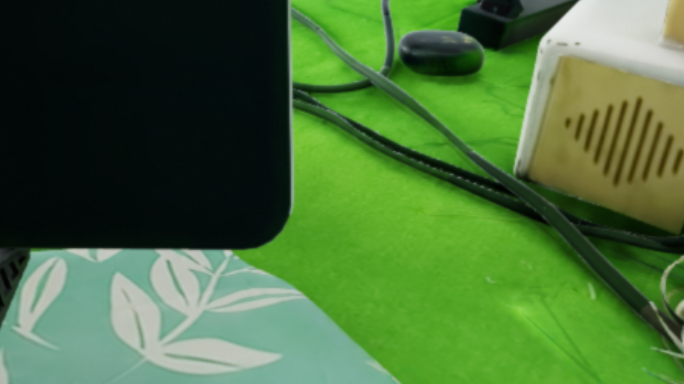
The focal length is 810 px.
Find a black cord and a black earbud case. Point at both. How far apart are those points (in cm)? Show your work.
Black cord: at (294, 93), depth ≈ 48.8 cm
Black earbud case: at (439, 49), depth ≈ 52.3 cm
Offset across the image ≈ 9.7 cm
Depth offset = 52.3 - 48.8 = 3.5 cm
Total distance = √(offset across the image² + depth offset²) = √(9.7² + 3.5²) = 10.3 cm
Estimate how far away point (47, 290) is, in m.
0.310
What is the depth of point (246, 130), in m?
0.173
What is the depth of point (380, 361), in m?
0.294
